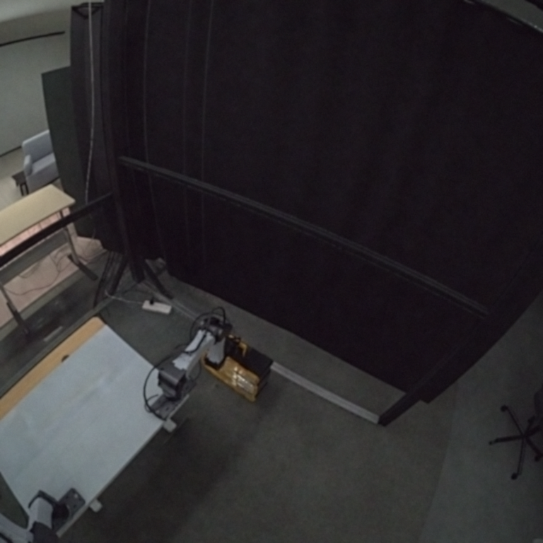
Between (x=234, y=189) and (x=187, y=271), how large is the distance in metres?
0.896

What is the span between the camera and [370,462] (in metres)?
1.309

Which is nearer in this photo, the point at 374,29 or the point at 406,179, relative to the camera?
the point at 374,29

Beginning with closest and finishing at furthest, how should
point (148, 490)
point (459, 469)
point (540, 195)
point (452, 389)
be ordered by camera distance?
point (540, 195)
point (148, 490)
point (459, 469)
point (452, 389)

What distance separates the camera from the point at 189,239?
71.18 inches

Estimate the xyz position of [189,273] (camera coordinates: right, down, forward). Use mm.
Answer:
(-619, 13, 2080)

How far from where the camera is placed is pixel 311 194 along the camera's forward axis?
1248 mm

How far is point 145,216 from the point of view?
1.999 m

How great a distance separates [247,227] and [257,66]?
834 millimetres

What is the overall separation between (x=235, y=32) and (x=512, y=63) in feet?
3.713

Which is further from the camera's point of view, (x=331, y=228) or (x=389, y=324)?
(x=389, y=324)

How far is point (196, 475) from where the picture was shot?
1.173 meters

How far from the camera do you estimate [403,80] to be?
795 millimetres

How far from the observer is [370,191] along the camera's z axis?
3.668ft

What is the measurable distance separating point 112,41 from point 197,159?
0.860 meters

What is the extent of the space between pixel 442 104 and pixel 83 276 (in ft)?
8.861

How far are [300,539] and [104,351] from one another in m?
1.317

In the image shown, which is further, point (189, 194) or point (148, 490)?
point (189, 194)

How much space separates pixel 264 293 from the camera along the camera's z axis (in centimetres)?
183.8

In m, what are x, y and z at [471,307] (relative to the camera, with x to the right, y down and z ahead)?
(0.708, 0.127, 0.823)

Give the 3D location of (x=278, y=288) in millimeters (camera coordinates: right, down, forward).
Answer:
(45, 105, 1710)

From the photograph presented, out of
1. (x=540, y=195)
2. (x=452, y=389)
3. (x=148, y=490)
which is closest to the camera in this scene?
(x=540, y=195)

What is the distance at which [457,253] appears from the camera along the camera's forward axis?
103.2cm
